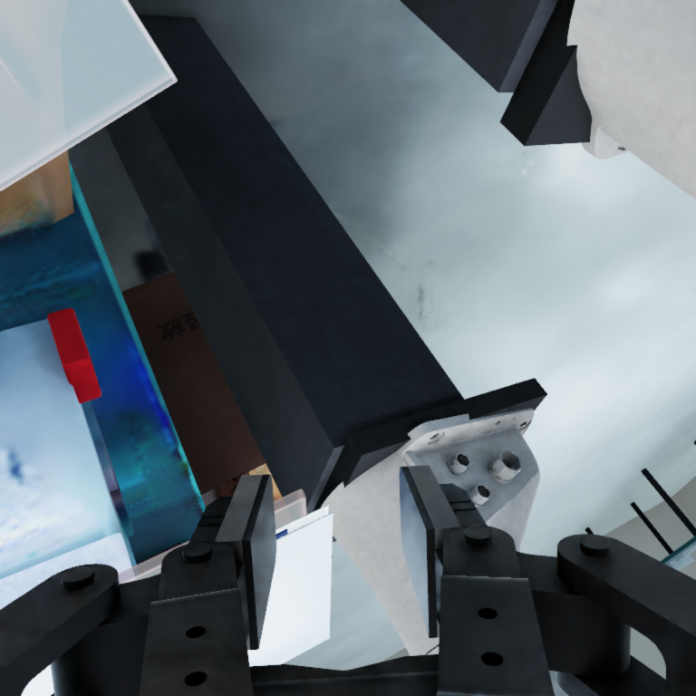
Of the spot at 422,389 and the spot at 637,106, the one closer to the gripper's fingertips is the spot at 637,106.
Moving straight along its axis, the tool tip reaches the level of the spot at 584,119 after 17.4 centimeters.
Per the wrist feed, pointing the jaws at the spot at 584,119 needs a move up.
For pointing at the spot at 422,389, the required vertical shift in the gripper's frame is down.
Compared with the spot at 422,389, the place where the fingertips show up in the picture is lower.
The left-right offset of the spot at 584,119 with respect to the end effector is 12.1 centimeters to the right.
